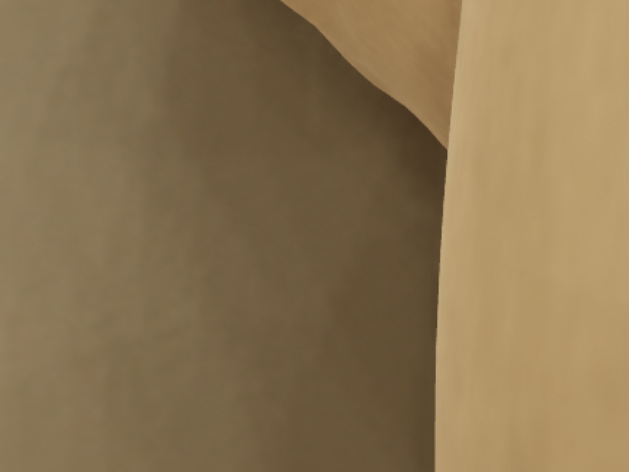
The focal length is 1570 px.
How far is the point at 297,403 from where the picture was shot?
165 millimetres

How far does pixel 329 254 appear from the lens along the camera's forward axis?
177mm

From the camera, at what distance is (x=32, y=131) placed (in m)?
0.168

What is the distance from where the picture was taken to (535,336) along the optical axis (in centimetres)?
6.9

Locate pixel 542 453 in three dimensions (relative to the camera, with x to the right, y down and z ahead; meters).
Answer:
(0.010, 0.009, 0.067)

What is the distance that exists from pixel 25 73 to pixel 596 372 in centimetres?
11.9

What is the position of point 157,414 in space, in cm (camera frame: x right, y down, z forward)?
(-1.5, 1.7, 15.7)

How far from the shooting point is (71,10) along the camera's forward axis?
0.589 feet

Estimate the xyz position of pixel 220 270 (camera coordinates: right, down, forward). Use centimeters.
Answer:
(-1.0, 0.4, 17.0)

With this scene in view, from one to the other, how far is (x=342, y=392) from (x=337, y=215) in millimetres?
23

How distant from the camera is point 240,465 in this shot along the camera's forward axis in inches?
6.23

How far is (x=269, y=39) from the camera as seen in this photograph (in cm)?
19.0

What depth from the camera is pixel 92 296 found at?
6.34 inches

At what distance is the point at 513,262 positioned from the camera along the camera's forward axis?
72 mm
